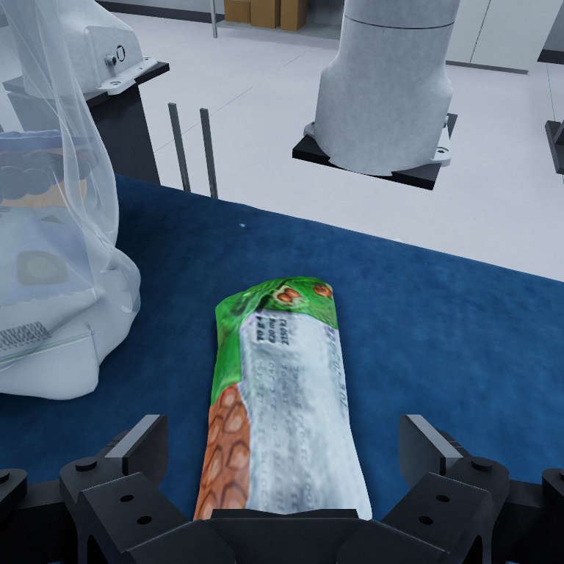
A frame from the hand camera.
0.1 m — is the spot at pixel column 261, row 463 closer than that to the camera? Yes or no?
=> no
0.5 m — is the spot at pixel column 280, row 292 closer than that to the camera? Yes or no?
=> yes
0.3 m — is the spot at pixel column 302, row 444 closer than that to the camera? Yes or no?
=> yes
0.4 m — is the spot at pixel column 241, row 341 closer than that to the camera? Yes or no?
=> yes
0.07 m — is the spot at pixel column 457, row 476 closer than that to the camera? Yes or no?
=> no
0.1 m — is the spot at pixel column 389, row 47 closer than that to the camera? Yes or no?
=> no
